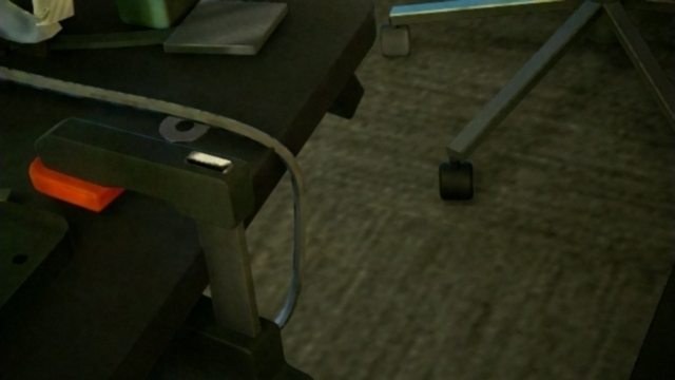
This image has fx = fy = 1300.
Compared with the surface at (406, 325), the surface at (486, 84) is farther from the lens by 0.39 m.
Compared with the surface at (246, 207), the surface at (573, 7) is farther from the lens by 1.55 m.
Compared with the surface at (232, 15), the surface at (458, 62) is farther from the lens by 1.54 m.
Judging by eye, the surface at (341, 132) is 2.02 m from the camera.
